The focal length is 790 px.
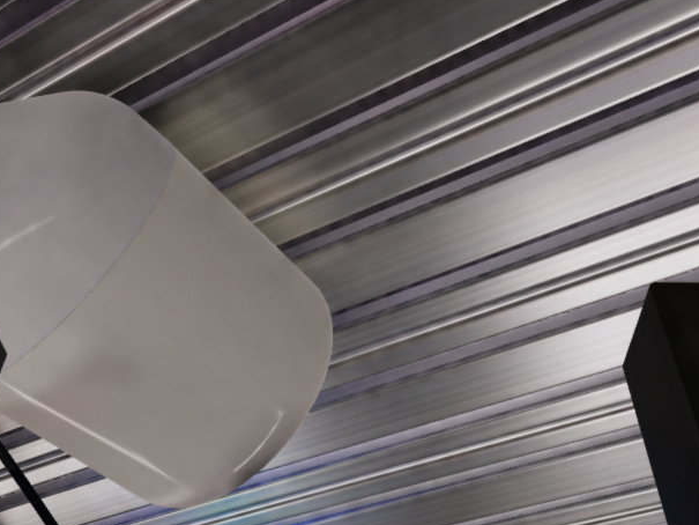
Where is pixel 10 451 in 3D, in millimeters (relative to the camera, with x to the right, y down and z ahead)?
(-173, 96, 403)

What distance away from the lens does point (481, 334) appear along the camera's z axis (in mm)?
327

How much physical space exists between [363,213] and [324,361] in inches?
2.77

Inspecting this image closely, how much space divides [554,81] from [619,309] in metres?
0.10

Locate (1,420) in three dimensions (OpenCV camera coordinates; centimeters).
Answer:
(-17.1, 7.7, 38.7)

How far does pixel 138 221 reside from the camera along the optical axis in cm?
21.5

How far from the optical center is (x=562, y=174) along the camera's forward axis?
0.28m

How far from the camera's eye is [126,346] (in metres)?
0.22

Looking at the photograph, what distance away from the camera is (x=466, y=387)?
1.140 ft

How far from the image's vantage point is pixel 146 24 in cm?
25.3

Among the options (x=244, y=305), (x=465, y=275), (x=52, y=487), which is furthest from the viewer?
(x=52, y=487)

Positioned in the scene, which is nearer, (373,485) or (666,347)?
(666,347)

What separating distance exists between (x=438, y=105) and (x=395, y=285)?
0.08m

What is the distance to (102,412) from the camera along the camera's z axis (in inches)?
8.78

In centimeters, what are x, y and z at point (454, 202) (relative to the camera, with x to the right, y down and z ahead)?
(3.8, -2.2, 28.6)

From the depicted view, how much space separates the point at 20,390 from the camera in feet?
0.71

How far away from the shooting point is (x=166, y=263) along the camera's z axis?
220mm

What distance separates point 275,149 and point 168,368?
0.10m

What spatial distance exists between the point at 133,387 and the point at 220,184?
102 mm

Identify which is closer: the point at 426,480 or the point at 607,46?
the point at 607,46

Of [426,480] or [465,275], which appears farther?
[426,480]

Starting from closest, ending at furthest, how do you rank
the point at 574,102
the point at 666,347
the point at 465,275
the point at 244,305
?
the point at 666,347, the point at 244,305, the point at 574,102, the point at 465,275

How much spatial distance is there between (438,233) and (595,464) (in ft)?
0.52
